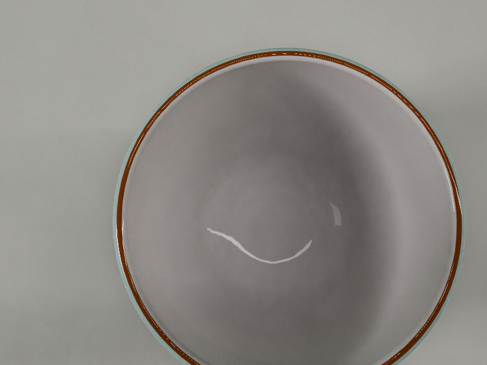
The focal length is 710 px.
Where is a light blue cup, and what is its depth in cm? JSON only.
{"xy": [349, 231], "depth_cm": 20.9}
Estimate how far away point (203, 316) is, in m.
0.19
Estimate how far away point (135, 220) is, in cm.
16.1
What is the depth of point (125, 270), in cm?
14.8
